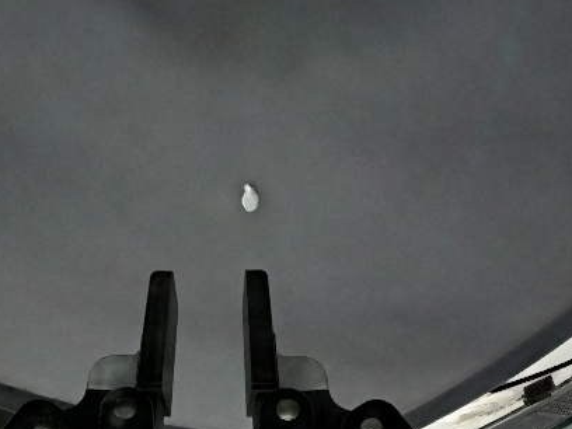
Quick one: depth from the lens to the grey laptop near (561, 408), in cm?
62.3 cm
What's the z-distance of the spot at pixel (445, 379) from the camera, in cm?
38.6 cm
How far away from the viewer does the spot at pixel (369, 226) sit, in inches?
8.4 in
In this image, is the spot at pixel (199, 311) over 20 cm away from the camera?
yes
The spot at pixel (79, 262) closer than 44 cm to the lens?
yes
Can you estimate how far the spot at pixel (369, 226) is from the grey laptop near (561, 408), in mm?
728 mm
